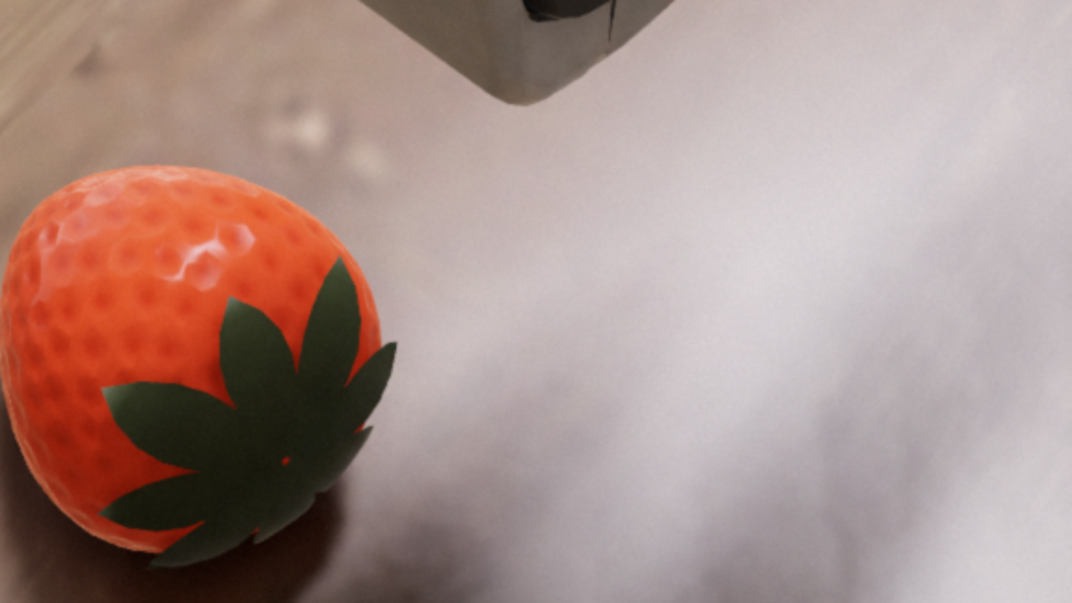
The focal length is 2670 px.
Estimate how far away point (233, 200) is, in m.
0.283
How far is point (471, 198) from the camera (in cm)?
33.2
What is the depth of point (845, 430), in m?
0.314
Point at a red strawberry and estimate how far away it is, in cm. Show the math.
Position in the image: (155, 358)
Opposite edges: (97, 173), (277, 532)
Apparent size = sqrt((277 - 97)**2 + (532 - 173)**2) = 402 px
True size ~ 4.3 cm
Depth = focal length * true size / apparent size = 2670 * 4.3 / 402 = 28.6 cm
